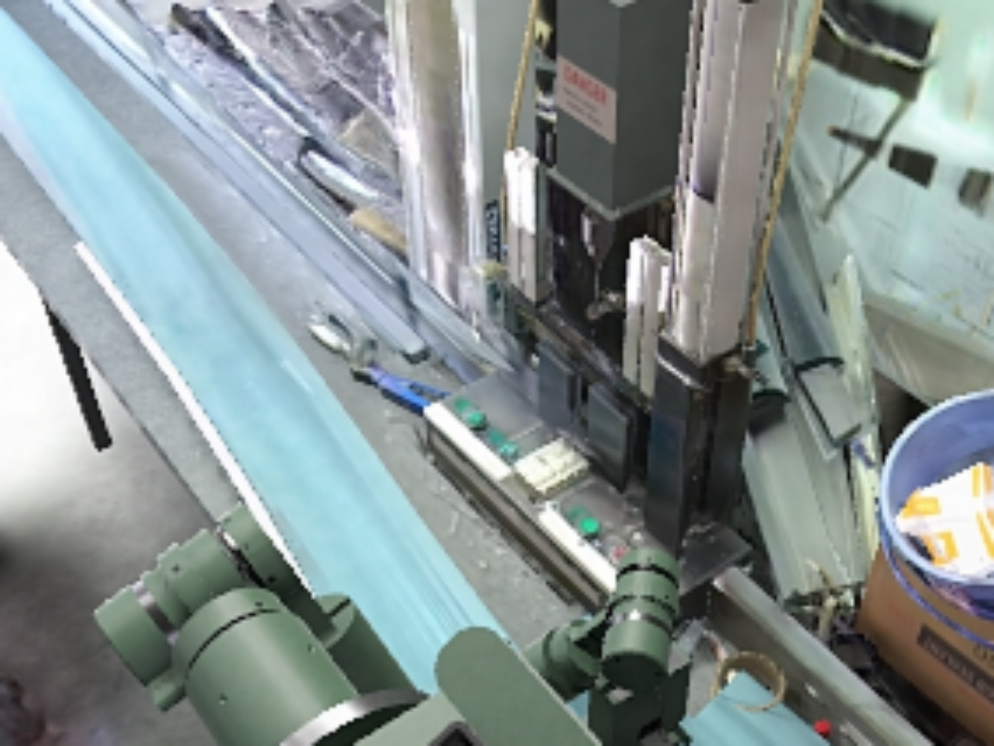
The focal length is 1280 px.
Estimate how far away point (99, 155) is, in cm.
224.9
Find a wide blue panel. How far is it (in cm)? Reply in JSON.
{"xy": [358, 558], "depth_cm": 160.7}
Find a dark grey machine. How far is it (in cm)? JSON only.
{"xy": [638, 127], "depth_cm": 131.9}
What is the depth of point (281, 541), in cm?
164.9
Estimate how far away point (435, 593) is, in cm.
154.2
